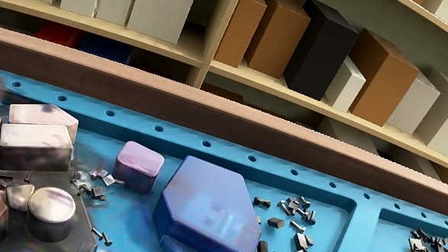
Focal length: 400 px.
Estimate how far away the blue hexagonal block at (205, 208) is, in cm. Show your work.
Real size ≈ 2.5 cm
Edge pixels: (161, 191), (261, 231)
Size in the image = sqrt((261 - 161)^2 + (231 - 191)^2) = 108 px
Depth = focal length * real size / size in the image = 400 * 2.5 / 108 = 9.3 cm
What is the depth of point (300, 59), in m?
1.07
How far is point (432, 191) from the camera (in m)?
0.14
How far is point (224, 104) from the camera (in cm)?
12.1
